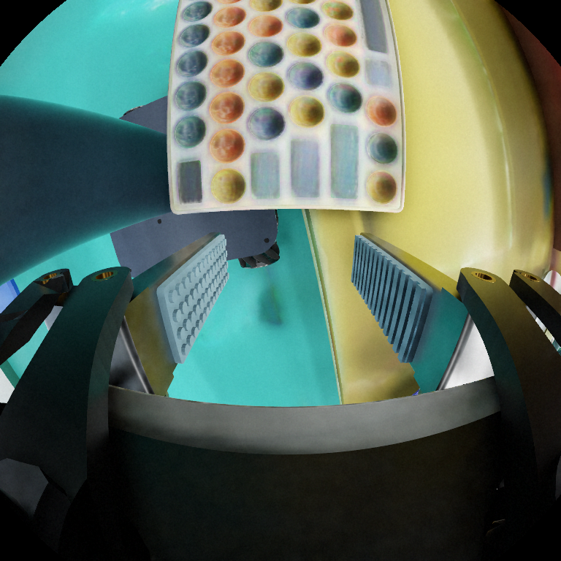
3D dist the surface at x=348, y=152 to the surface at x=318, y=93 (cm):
3.2
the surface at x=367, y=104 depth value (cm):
8.8
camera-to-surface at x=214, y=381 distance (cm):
116.3
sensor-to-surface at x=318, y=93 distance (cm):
8.7
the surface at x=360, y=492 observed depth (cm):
1.2
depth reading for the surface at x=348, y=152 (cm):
9.8
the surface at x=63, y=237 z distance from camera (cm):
14.4
